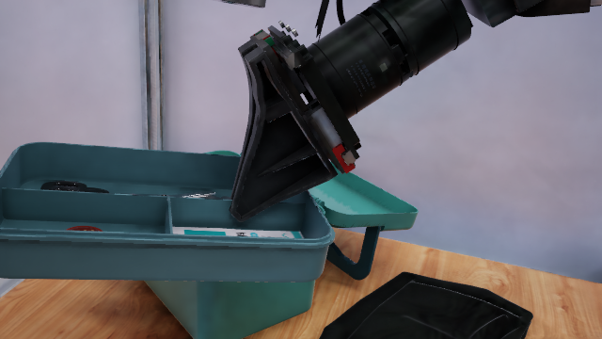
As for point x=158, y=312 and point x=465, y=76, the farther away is point x=465, y=76.
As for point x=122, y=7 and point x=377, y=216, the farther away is point x=122, y=7.
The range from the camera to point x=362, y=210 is 0.761 m.
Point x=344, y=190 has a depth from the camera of 0.829 m.
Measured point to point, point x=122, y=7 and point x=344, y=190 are 0.412 m apart.
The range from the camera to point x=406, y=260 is 0.795 m.
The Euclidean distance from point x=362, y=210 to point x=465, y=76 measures 0.234 m.
